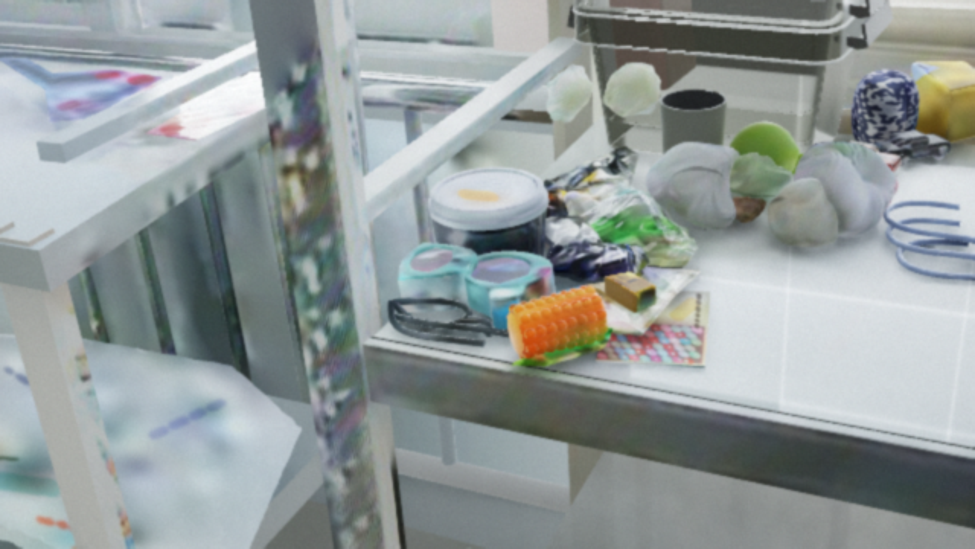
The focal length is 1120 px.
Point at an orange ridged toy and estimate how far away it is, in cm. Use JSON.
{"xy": [543, 325], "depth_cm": 74.0}
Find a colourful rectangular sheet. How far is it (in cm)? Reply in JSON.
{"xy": [668, 330], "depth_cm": 77.9}
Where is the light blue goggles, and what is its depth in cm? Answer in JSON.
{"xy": [505, 272], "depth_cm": 81.7}
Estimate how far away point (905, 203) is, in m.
0.914
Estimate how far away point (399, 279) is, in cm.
81.7
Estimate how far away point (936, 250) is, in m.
0.843
